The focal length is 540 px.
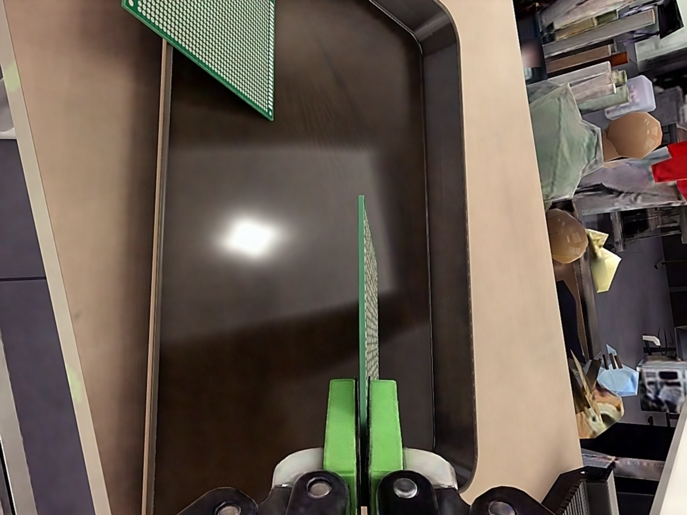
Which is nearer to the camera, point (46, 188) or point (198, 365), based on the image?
point (46, 188)

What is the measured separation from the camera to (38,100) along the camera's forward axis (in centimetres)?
22.3

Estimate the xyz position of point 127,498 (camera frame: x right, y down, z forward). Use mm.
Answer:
(-93, 104, 235)

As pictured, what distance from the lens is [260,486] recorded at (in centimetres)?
28.7

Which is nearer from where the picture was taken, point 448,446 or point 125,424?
point 125,424

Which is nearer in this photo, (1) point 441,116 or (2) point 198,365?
(2) point 198,365

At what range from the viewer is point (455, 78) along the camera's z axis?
0.467m

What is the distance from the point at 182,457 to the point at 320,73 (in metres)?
0.250

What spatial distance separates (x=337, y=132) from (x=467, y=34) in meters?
0.274

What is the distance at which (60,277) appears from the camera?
8.92 inches

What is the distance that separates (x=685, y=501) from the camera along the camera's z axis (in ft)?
4.121

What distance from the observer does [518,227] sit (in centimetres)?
61.9

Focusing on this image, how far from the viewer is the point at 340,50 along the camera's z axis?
383mm

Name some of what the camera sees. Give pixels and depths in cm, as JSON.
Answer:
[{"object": "green pcb", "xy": [366, 280], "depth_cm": 15.6}]

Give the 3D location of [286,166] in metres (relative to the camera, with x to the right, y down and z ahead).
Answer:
(-0.035, -0.055, 0.328)

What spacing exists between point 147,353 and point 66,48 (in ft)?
0.454

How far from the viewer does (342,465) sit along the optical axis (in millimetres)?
124

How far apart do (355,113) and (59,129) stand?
21.1 cm
